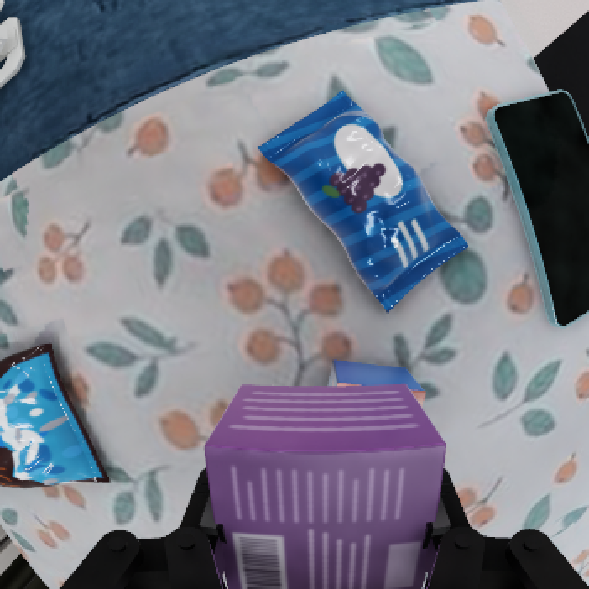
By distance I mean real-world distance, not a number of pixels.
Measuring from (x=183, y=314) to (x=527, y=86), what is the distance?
0.275 meters

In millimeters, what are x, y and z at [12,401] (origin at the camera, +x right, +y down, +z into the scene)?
(-191, 81, 203)

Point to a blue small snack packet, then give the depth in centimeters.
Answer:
[358,172], 17.7 centimeters

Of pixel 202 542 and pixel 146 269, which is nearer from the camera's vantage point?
pixel 202 542

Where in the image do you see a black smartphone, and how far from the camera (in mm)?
(583, 222), 195 mm

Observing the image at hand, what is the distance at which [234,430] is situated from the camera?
10.0 cm

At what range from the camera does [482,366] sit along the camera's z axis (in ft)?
0.727

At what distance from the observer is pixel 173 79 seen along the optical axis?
20.9cm

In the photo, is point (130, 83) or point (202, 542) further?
point (130, 83)

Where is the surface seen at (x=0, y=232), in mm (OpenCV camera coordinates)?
(-224, -36, 225)

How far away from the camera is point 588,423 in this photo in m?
0.224

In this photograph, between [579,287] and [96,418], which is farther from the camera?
[96,418]

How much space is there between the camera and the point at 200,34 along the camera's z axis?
0.204 metres

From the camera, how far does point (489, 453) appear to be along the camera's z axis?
0.228 meters

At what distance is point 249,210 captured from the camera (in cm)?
21.6

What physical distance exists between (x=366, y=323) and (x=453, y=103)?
0.149 meters

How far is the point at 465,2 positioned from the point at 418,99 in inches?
3.87

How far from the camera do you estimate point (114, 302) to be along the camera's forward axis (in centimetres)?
22.5

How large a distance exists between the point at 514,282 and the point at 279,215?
0.155 metres

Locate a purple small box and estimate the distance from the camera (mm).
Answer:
(326, 455), 88 mm
